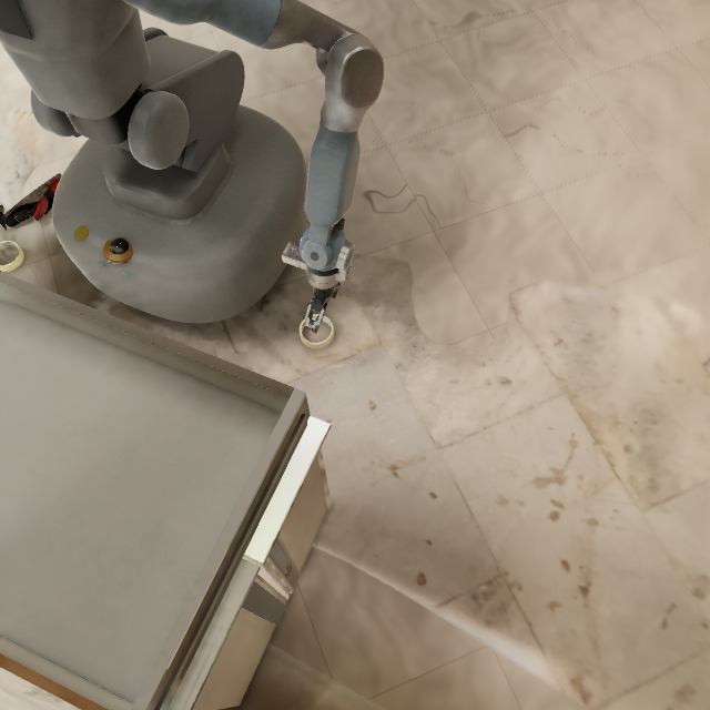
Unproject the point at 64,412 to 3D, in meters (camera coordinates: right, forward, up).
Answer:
(-0.473, 1.151, -0.093)

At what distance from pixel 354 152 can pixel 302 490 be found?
60.8cm

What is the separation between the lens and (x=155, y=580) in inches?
40.55

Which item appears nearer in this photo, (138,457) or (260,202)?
(138,457)

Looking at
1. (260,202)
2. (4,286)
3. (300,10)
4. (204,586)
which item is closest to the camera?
(204,586)

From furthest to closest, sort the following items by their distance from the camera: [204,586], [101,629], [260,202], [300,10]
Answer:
[260,202]
[300,10]
[101,629]
[204,586]

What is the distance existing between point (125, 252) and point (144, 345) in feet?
1.657

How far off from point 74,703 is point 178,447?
0.395 meters

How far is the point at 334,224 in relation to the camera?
1334 millimetres

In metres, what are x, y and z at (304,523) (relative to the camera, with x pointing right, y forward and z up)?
(-0.096, 1.348, -0.321)

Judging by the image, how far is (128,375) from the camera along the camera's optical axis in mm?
1179

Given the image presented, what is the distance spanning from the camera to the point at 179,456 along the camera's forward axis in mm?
1114

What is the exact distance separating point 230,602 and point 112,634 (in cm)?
16.7

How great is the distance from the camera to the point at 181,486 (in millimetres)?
1092

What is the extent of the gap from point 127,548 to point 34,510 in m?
0.160

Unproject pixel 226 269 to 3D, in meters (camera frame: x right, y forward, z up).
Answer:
(-0.283, 1.563, 0.190)

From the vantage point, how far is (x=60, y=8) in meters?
1.024

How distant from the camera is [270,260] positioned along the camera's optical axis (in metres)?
1.645

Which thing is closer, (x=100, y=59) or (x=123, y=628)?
(x=123, y=628)

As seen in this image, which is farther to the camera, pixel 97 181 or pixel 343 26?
pixel 97 181

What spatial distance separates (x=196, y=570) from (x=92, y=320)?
427mm

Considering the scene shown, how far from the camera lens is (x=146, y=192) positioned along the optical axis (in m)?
1.533

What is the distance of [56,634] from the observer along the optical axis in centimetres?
100.0
